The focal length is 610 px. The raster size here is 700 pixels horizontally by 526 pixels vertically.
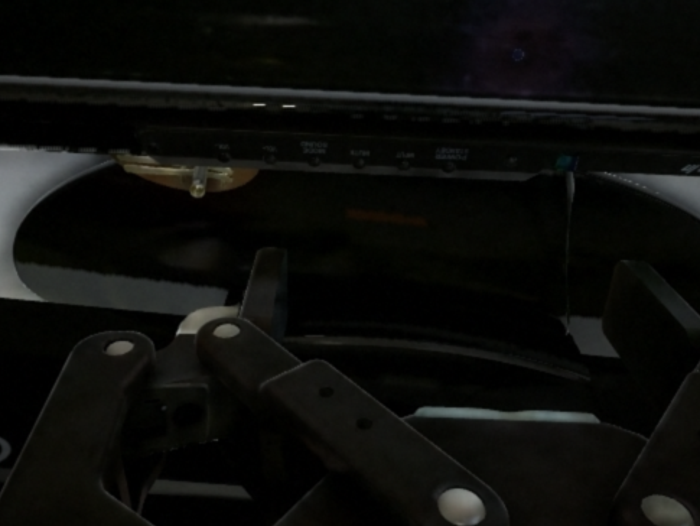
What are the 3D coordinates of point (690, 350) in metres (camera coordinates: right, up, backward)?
(0.068, -0.018, -0.123)

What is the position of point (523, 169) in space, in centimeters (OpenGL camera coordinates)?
(5.0, 2.7, -17.6)

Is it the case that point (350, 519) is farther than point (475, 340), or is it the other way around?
point (475, 340)

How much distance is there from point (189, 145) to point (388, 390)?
6.09 inches

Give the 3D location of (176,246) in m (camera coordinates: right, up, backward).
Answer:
(-0.086, 0.008, -0.300)

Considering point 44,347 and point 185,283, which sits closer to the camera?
point 44,347

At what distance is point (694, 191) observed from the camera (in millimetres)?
284

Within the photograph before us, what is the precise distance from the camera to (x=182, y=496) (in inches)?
9.48

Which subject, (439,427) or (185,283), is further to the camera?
(185,283)

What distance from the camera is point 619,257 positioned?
302mm

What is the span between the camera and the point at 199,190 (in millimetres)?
241

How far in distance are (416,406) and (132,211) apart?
16.0cm

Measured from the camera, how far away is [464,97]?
0.544 feet

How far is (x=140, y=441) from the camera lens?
0.112 meters

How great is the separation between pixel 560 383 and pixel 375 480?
240 mm

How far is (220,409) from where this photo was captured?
115mm

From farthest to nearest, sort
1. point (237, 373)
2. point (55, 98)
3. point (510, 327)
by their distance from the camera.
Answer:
point (510, 327), point (55, 98), point (237, 373)

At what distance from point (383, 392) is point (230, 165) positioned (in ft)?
0.453

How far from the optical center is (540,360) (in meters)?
0.288

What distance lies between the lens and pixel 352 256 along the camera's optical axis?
0.992 feet

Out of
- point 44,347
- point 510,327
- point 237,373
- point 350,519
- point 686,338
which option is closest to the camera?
point 350,519

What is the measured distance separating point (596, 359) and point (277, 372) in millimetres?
249

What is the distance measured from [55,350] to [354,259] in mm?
143
